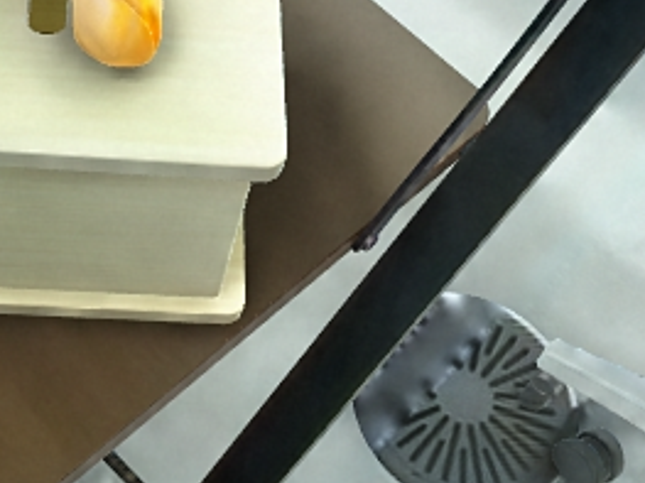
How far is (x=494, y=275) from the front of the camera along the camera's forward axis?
1.347 m

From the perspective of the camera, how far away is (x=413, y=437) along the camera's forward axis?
123.8 centimetres

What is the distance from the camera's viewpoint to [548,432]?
1.269m

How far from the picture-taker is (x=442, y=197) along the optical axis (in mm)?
548

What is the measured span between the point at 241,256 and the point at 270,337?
2.589 ft

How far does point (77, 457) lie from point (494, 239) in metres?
0.977

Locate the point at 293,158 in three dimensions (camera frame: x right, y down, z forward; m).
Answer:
(-0.012, -0.035, 0.517)

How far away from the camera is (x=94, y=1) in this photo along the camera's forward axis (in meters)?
0.370

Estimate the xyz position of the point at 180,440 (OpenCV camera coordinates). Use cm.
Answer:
(-13.6, 18.8, 119.1)

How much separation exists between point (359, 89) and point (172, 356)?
153mm

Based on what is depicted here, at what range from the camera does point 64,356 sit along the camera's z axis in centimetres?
45.3

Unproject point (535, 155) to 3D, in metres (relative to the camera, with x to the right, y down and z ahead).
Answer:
(0.089, -0.037, 0.526)

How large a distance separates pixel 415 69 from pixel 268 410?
0.180 metres

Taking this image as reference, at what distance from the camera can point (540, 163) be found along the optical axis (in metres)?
0.526

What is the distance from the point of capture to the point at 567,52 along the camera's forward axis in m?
0.513

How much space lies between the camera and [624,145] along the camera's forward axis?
146.8 centimetres
